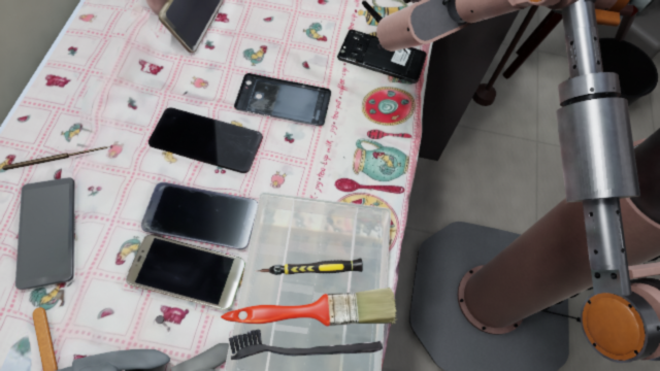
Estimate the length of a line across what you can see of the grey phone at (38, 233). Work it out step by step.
Real size ≈ 7.4 cm
Endpoints: (18, 233), (74, 233)
Size in pixels = 74 - 18 = 56 px
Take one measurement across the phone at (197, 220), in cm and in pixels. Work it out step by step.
Real size ≈ 7.9 cm
Endpoints: (194, 241), (203, 189)
Size in pixels = sqrt((203 - 194)^2 + (241 - 189)^2) = 53 px
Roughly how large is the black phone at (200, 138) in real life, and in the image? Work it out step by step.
Real size ≈ 16.5 cm
Endpoints: (156, 125), (256, 154)
Size in pixels = sqrt((256 - 156)^2 + (154 - 125)^2) = 104 px
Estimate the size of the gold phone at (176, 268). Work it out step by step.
Real size ≈ 15.0 cm
Endpoints: (134, 257), (239, 286)
Size in pixels = sqrt((239 - 134)^2 + (286 - 257)^2) = 109 px
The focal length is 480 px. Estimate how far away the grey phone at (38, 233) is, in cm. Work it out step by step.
Distance from the camera = focal length * real size / size in pixels = 480 * 7.4 / 56 = 63.4 cm
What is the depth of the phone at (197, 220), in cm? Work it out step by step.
Distance from the camera = focal length * real size / size in pixels = 480 * 7.9 / 53 = 71.5 cm
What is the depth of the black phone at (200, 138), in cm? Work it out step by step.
Distance from the camera = focal length * real size / size in pixels = 480 * 16.5 / 104 = 76.2 cm
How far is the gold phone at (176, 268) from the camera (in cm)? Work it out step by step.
Distance from the camera = focal length * real size / size in pixels = 480 * 15.0 / 109 = 66.1 cm
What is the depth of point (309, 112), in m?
0.80
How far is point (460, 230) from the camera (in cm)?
158.1
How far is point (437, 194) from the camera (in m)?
1.67
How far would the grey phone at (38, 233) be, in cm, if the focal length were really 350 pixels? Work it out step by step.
Distance from the camera = focal length * real size / size in pixels = 350 * 7.4 / 56 = 46.2 cm
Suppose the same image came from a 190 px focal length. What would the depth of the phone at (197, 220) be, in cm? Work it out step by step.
Distance from the camera = focal length * real size / size in pixels = 190 * 7.9 / 53 = 28.3 cm
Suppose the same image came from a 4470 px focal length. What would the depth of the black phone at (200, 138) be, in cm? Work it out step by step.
Distance from the camera = focal length * real size / size in pixels = 4470 * 16.5 / 104 = 709.2 cm
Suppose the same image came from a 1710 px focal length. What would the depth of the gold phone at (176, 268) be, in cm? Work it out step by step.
Distance from the camera = focal length * real size / size in pixels = 1710 * 15.0 / 109 = 235.3 cm
